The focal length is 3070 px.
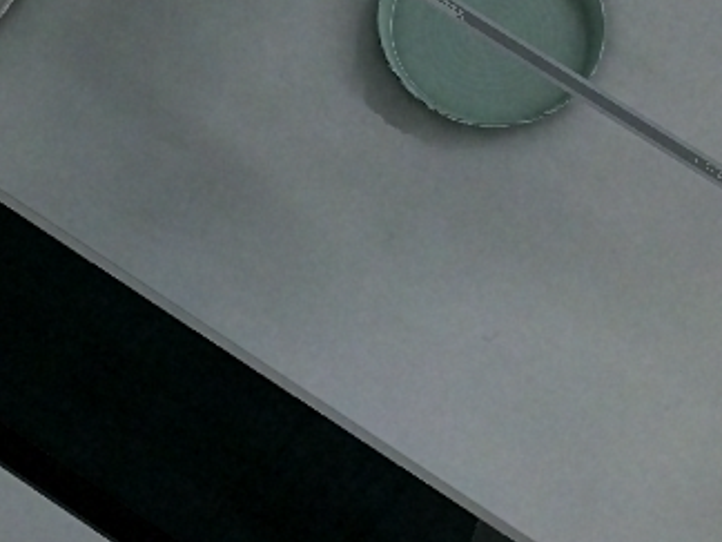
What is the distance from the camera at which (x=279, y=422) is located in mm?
3131

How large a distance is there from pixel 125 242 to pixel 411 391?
253 mm

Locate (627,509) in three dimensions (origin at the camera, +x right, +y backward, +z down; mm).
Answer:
(203, -2344, 182)

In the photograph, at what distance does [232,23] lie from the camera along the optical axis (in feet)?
8.132

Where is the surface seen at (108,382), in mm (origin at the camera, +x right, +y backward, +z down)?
(-259, -3135, 114)

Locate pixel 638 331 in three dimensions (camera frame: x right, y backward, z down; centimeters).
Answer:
(21.7, -240.0, 4.7)

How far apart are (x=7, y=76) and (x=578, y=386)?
518 millimetres

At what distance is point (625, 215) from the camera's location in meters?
2.437

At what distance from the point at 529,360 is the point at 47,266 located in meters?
0.918

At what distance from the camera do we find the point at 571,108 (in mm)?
2470

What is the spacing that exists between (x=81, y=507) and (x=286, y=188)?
75.0 centimetres

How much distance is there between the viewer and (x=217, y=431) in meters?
3.123

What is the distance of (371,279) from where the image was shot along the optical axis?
7.881 ft

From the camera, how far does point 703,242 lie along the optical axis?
7.981ft

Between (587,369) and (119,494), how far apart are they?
834 millimetres

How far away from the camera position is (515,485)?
2346 millimetres

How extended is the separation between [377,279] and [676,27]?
1.096ft

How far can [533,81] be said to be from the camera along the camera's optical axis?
2472 mm
